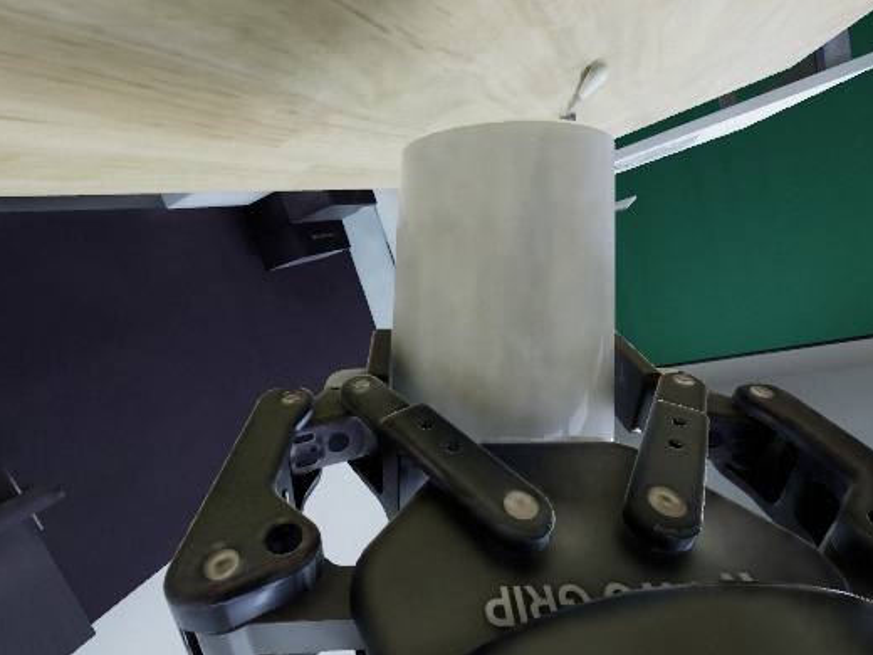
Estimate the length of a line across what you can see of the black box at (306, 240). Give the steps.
Actual size ≈ 22.4 cm
Edges: (258, 253), (345, 231)
Size in pixels = √((345 - 258)² + (253 - 231)²) = 90 px
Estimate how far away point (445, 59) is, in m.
0.21
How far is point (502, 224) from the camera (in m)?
0.11
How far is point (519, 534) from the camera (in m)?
0.07
